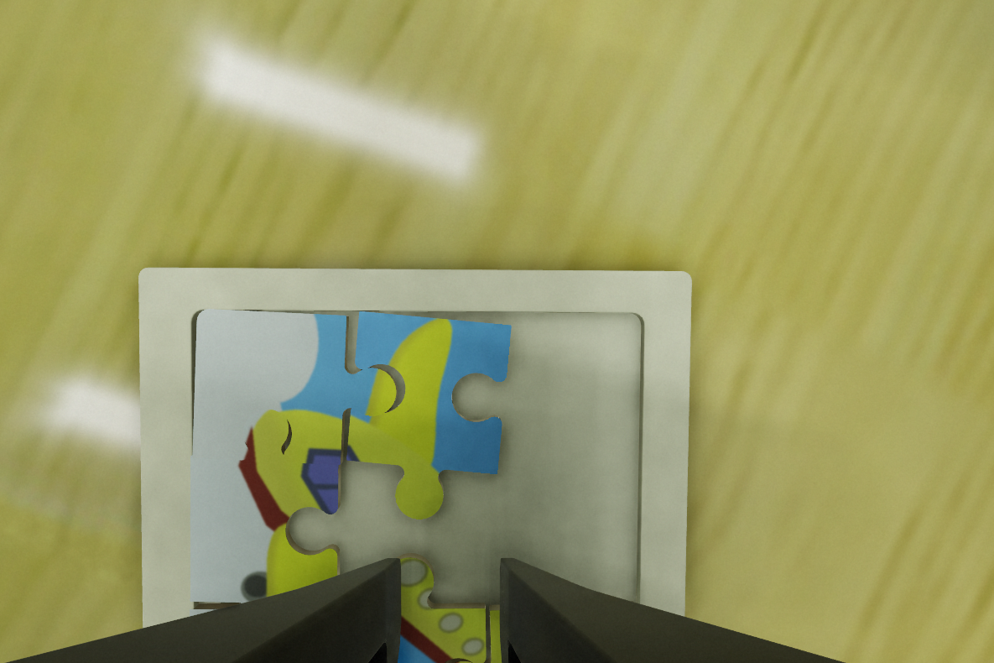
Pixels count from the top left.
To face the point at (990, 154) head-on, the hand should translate 11 cm to the right and 8 cm up.
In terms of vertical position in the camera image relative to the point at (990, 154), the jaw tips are further down.
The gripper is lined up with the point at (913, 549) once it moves 10 cm to the right and 0 cm up.
